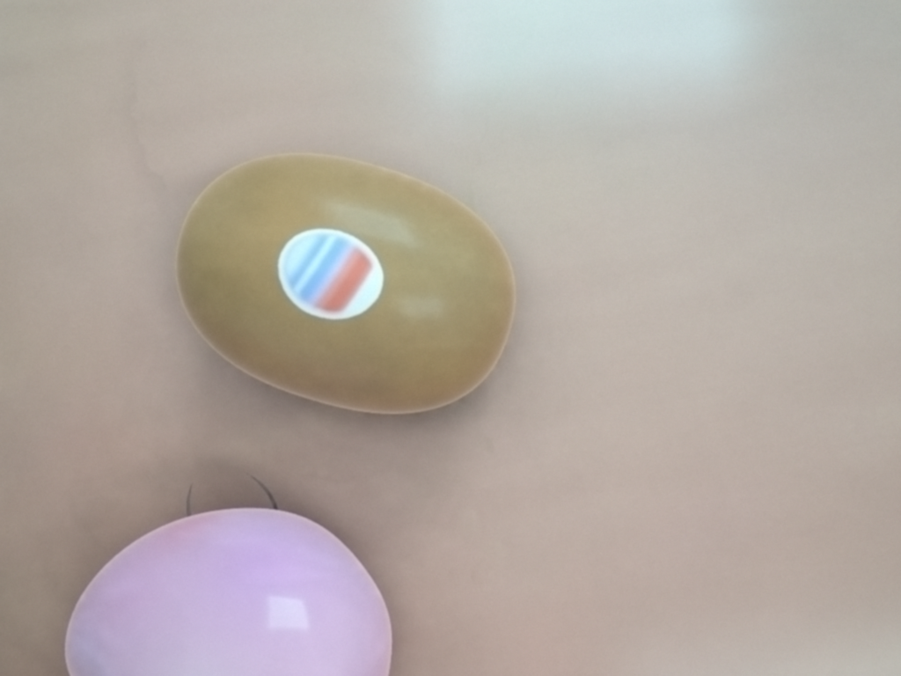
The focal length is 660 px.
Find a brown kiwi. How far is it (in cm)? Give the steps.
Pixel: (421, 269)
Opposite edges: (179, 235), (510, 330)
Apparent size = √((510 − 179)² + (330 − 235)²) = 344 px
Real size ≈ 7.2 cm
Distance = focal length × real size / apparent size = 660 × 7.2 / 344 = 13.8 cm
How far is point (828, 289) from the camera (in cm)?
18.8
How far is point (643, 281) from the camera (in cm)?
18.7
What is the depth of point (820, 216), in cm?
19.3
